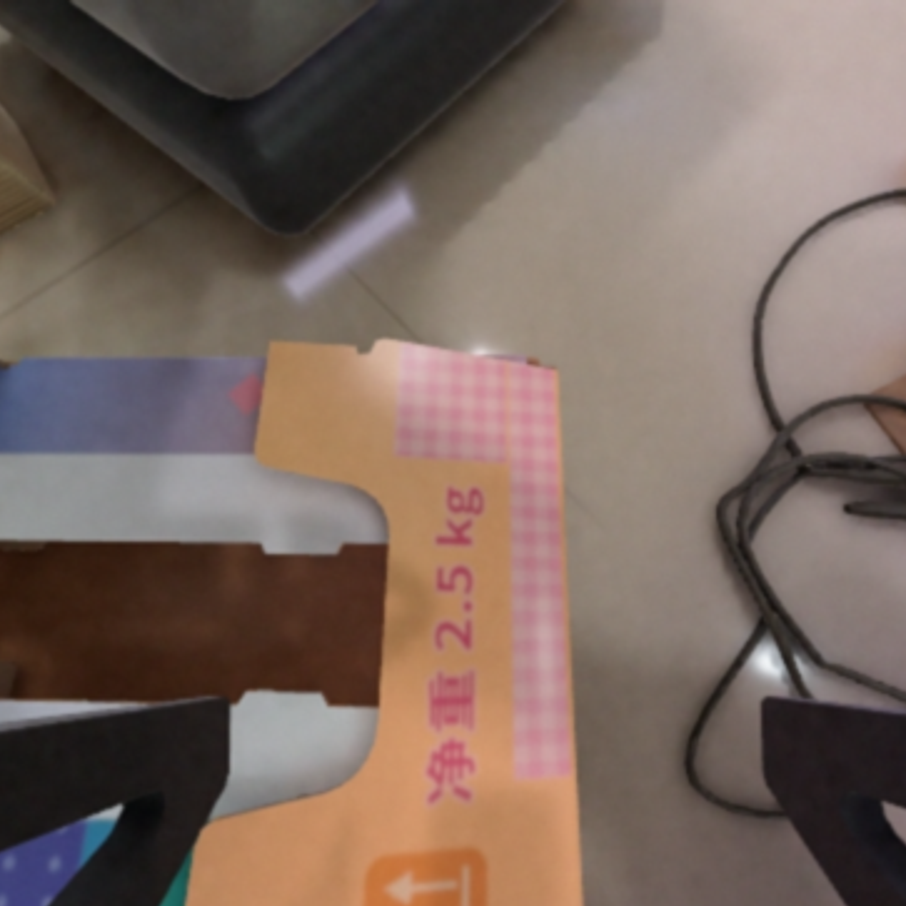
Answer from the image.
vertical error from the tool axis to the surface at (x=462, y=527), wrist view	up 2.7 cm
vertical error from the tool axis to the surface at (x=410, y=355), wrist view	up 10.5 cm
the surface at (x=410, y=355) along-axis offset from the jaw tips	11.5 cm
the surface at (x=462, y=527) forward distance from tips along the approach axis	10.2 cm
the surface at (x=410, y=355) L/R of the jaws	left
